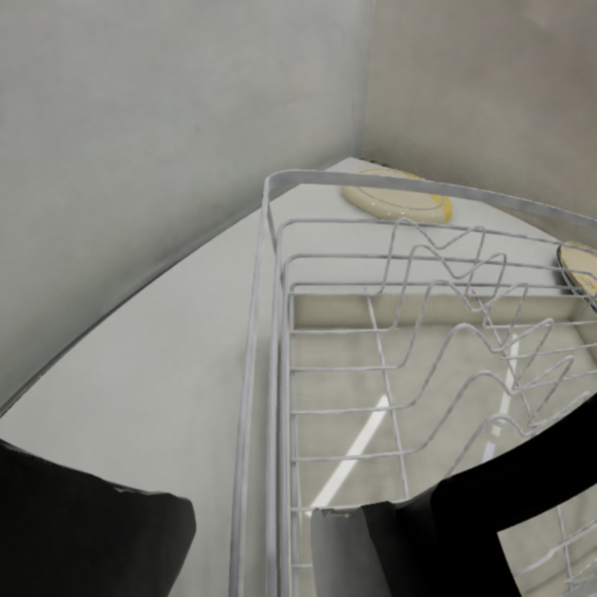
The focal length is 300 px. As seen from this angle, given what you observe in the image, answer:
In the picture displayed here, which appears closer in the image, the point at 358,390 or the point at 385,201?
the point at 358,390

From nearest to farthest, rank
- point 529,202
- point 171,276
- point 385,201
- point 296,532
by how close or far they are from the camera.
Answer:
point 296,532
point 529,202
point 171,276
point 385,201

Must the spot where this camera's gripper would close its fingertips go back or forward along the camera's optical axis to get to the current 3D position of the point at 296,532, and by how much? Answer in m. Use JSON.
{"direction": "forward", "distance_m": 0.061}

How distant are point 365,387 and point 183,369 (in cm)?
15.7

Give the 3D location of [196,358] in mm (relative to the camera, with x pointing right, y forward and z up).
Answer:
(-93, 261, -55)

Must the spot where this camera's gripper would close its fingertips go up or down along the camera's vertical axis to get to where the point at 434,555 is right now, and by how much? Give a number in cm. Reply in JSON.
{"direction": "up", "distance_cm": 3.8}

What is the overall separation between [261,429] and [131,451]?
10.8 cm

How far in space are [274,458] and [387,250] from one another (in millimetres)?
335

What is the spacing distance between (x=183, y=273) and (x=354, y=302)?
0.21 meters

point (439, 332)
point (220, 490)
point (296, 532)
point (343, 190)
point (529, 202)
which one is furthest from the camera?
point (343, 190)

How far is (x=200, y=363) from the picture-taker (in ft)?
0.84

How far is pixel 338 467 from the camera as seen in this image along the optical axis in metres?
0.18

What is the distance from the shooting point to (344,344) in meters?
0.26

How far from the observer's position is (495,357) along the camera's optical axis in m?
0.25

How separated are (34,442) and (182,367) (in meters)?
0.17

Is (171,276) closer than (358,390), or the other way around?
(358,390)

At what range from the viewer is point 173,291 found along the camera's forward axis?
0.32m

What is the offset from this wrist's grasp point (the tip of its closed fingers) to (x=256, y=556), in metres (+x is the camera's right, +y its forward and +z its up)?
(-0.015, 0.085, -0.120)

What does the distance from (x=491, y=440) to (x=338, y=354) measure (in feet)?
0.50

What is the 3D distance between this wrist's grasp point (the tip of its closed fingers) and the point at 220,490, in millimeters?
152

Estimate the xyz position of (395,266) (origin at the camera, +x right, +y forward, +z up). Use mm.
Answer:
(122, 364, 40)

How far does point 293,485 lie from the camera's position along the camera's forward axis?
14.3cm

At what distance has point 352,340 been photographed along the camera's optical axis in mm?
263

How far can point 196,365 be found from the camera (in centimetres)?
25.6

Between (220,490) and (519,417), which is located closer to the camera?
(220,490)

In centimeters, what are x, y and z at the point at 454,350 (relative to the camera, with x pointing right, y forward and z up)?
(14.7, 25.6, -4.9)

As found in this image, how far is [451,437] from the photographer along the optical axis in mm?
197
